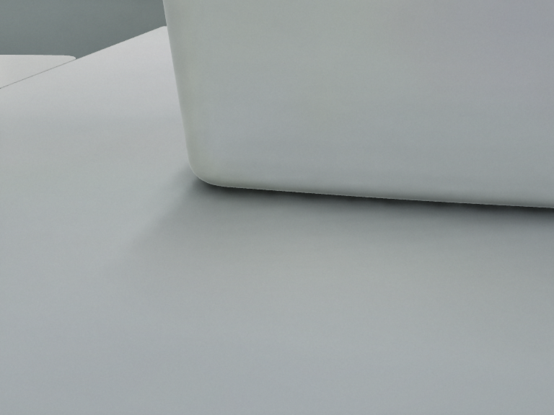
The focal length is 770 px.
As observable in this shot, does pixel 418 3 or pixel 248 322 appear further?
pixel 418 3

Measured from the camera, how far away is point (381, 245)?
0.307 meters

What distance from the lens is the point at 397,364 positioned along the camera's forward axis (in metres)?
0.226

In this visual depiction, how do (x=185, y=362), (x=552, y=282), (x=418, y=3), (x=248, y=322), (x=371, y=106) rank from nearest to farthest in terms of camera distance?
1. (x=185, y=362)
2. (x=248, y=322)
3. (x=552, y=282)
4. (x=418, y=3)
5. (x=371, y=106)

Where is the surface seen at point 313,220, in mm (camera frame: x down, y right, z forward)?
(6, 16, 332)

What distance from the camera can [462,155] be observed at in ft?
1.073

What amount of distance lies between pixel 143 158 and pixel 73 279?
5.85 inches

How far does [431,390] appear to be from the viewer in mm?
213

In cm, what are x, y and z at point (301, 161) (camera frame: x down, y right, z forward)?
(-2.1, 1.1, 34.5)

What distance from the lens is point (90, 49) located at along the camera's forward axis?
4.278 ft

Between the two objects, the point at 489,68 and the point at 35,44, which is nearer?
the point at 489,68

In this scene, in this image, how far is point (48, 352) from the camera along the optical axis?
0.235 meters

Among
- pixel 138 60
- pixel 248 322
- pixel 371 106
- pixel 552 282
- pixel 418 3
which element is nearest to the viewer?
pixel 248 322

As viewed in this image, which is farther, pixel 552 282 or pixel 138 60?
pixel 138 60

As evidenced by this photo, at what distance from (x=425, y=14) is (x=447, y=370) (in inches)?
5.92

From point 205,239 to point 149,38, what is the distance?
1.860 ft

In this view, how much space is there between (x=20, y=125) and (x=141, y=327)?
28.9cm

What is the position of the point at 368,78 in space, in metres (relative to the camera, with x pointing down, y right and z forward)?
(-0.054, 0.039, 0.322)

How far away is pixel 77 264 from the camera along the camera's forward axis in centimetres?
29.5

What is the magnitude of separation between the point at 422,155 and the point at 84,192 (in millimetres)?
161

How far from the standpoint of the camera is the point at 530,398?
0.209 metres

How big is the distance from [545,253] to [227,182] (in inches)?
5.72

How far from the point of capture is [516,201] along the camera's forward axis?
332 millimetres
